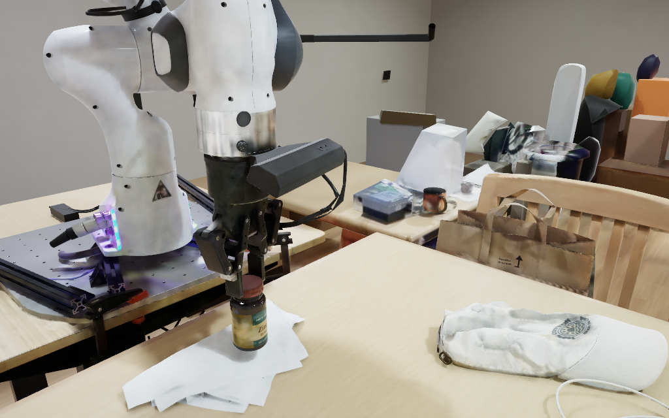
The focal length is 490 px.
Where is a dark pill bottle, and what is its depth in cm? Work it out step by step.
Position in the image: (243, 312)
Endpoints: (231, 323), (267, 320)
Apparent size = sqrt((267 - 231)**2 + (323 - 320)**2) = 36 px
Actual size ~ 4.5 cm
Depth = focal length * actual size / apparent size = 490 * 4.5 / 36 = 61.2 cm
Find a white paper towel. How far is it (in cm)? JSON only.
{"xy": [210, 371], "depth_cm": 62.7}
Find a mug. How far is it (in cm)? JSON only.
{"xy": [434, 204], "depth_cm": 212.9}
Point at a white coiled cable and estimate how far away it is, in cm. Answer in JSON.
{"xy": [583, 380], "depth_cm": 59.0}
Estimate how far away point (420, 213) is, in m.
2.136
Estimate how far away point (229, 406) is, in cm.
58.9
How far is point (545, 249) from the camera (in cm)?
90.1
